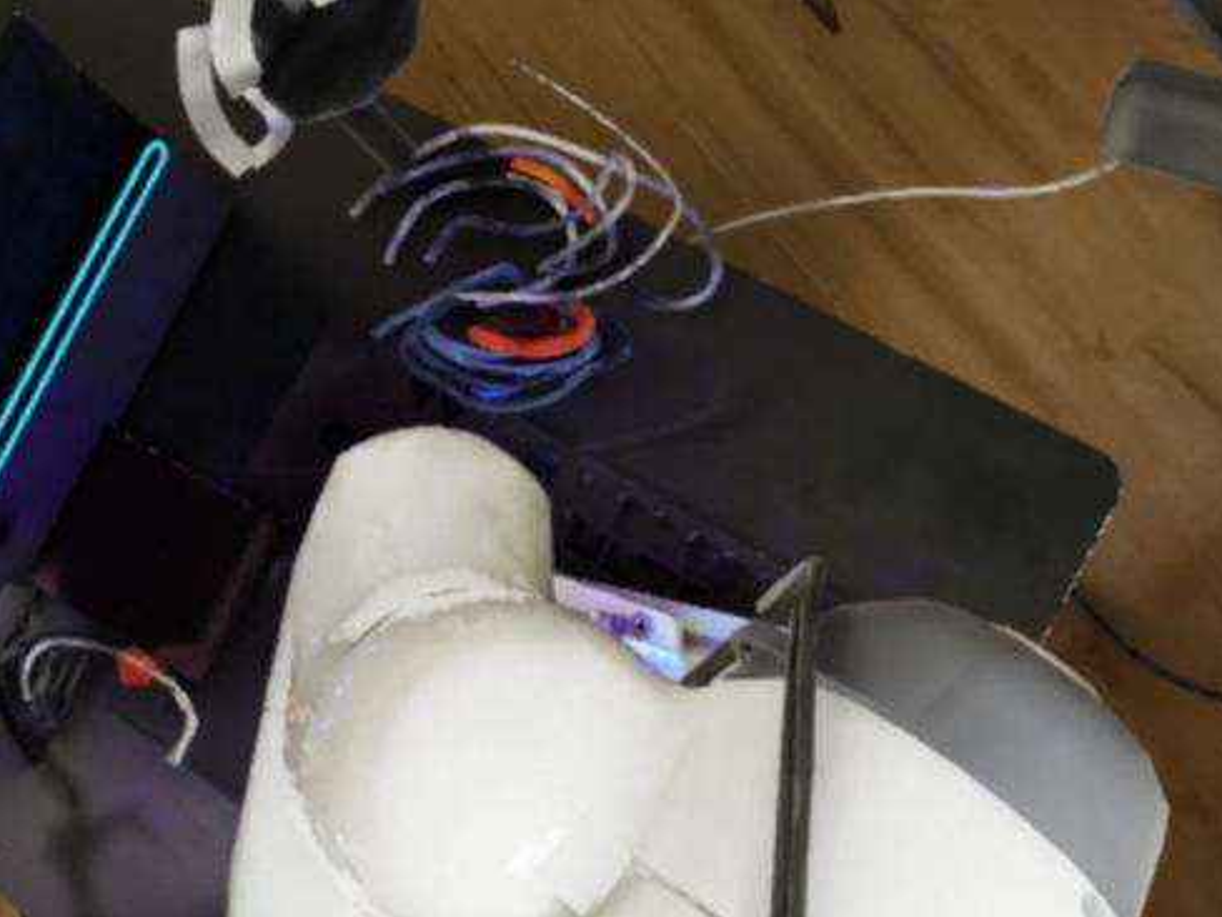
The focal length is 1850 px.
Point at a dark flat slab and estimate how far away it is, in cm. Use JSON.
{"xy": [181, 542], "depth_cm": 122.6}
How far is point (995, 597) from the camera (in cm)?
108.9
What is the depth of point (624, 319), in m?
1.21
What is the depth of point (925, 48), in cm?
196.3
